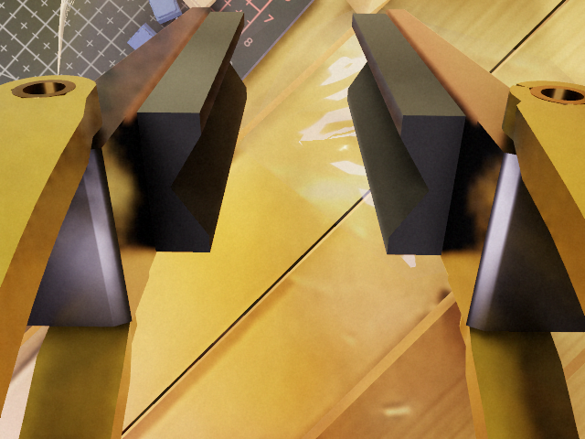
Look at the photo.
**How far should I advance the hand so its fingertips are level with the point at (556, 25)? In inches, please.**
2.6 inches

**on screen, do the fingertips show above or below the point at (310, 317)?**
above

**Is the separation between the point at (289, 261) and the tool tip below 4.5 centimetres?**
no

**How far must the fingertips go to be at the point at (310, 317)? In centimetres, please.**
9.1 centimetres

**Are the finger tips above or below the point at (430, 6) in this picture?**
below

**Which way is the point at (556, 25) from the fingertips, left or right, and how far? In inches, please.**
3.5 inches to the right

